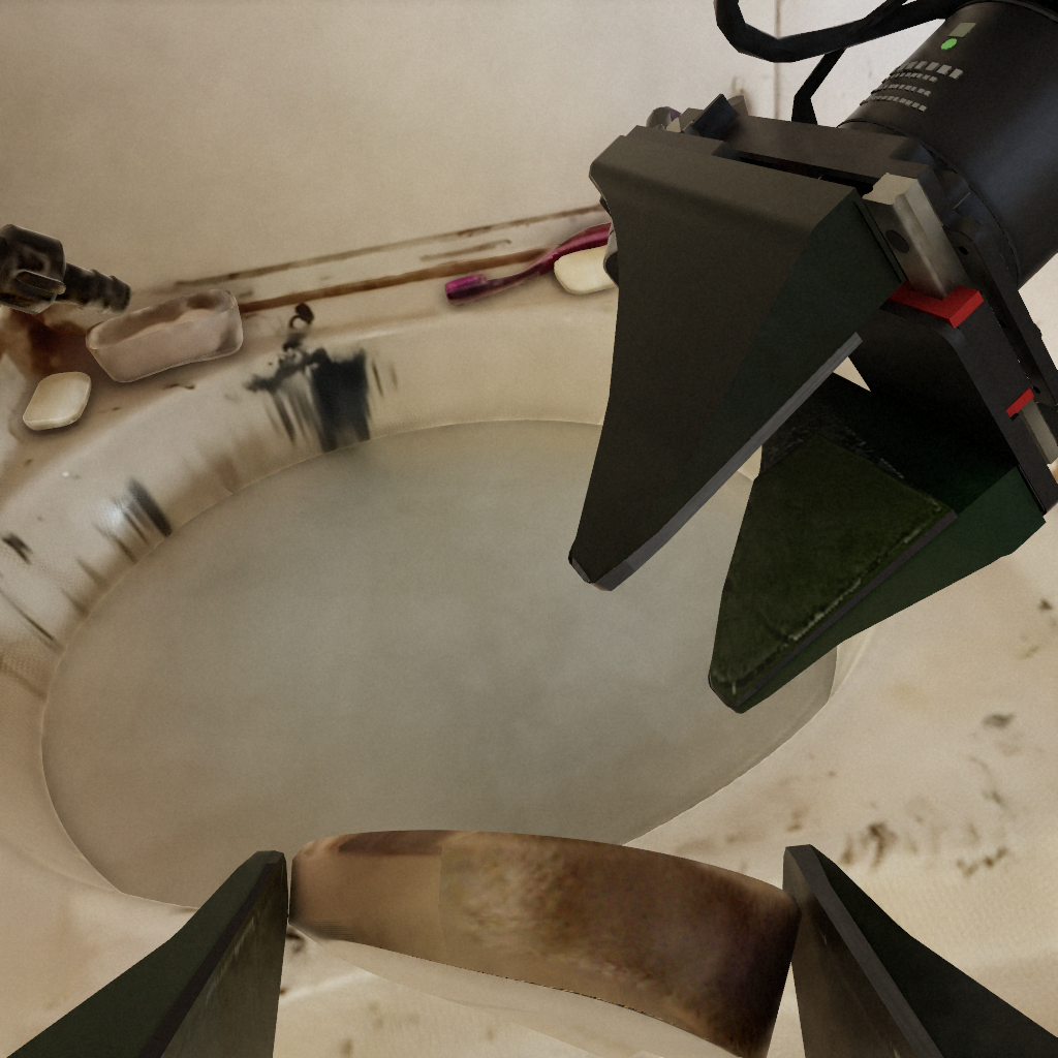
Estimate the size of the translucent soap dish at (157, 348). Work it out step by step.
Physical size ≈ 9.5 cm
Edge pixels: (93, 356), (240, 316)
Apparent size = sqrt((240 - 93)^2 + (356 - 316)^2) = 152 px
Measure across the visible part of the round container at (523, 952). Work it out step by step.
Physical size ≈ 7.2 cm
Edge pixels: (290, 882), (784, 987)
Apparent size = sqrt((784 - 290)^2 + (987 - 882)^2) = 505 px
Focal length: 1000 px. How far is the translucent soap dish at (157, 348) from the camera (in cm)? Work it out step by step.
Distance = focal length * physical size / apparent size = 1000 * 9.5 / 152 = 62.5 cm
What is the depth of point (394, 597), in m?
0.55
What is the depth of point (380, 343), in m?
0.70
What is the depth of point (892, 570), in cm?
21.3
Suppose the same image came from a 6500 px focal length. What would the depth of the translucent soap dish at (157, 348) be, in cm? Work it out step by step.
Distance = focal length * physical size / apparent size = 6500 * 9.5 / 152 = 406.2 cm
